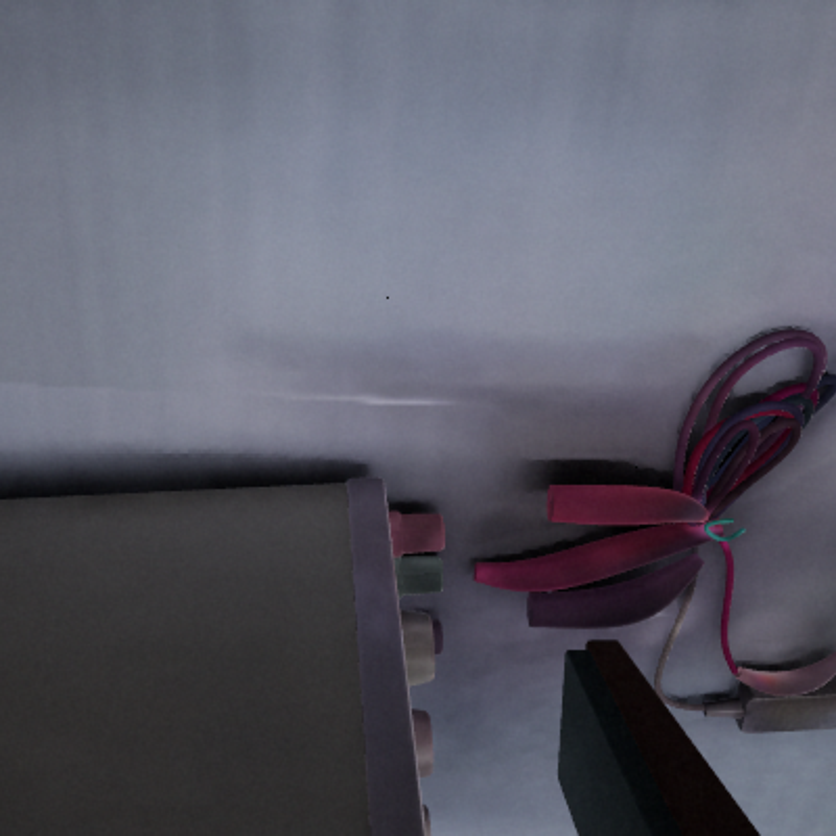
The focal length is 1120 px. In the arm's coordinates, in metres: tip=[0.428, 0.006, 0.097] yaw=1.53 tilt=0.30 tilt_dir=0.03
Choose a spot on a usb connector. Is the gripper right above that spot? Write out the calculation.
Usb connector: pixel (747, 705)
Where the gripper would land: (281, 221)
Offset right in the picture ≈ 0.160 m
Offset up in the picture ≈ -0.177 m
Picture right, in the arm's axes = (cos(yaw), sin(yaw)) = (cos(1.53), sin(1.53)) = (0.041, 0.999)
Picture up, in the arm's axes = (-sin(yaw), cos(yaw)) = (-0.999, 0.041)
Move = offset right · picture right + offset up · picture up = 0.160 · (0.041, 0.999) + (-0.177) · (-0.999, 0.041) = (0.183, 0.153) m
New position = tip + move = (0.428, 0.006) + (0.183, 0.153) = (0.611, 0.159) m
Distance to move = √(0.183² + 0.153²) = 0.239 m
Lined up (within 0.02 m)? 0.239 ≥ 0.02, so no
